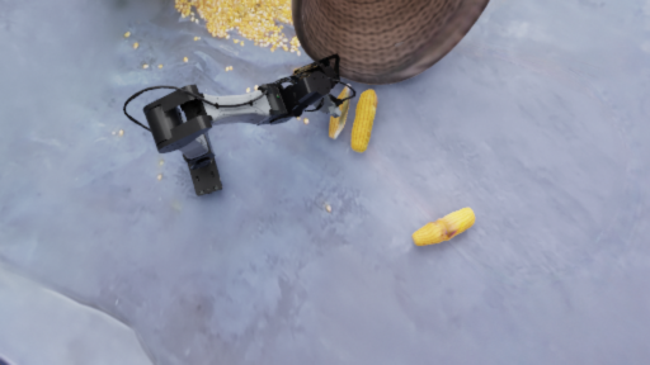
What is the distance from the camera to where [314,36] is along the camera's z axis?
1433 millimetres

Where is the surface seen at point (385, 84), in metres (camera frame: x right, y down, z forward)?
(0.160, -0.261, 1.565)

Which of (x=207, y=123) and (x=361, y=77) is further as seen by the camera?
(x=361, y=77)

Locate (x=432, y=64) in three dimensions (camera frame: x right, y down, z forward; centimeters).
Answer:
(27.6, -30.6, 152.2)

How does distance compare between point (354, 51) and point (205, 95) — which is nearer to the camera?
point (205, 95)

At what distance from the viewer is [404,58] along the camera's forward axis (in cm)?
154.4

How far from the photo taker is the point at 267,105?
49.73 inches

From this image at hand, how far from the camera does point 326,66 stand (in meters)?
1.395

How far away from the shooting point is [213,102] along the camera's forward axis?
1.155 meters

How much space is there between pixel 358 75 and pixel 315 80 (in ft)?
0.912

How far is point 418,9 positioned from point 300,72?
0.358 meters

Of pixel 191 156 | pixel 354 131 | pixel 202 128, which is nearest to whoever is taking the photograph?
pixel 202 128

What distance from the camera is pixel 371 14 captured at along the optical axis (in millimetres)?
1537

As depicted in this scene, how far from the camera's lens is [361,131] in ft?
4.959

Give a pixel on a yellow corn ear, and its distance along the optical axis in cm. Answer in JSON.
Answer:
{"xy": [446, 223], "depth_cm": 149.2}

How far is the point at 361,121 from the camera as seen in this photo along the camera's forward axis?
151.5 centimetres

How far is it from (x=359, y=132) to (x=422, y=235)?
11.99 inches

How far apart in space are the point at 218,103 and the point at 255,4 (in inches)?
20.37
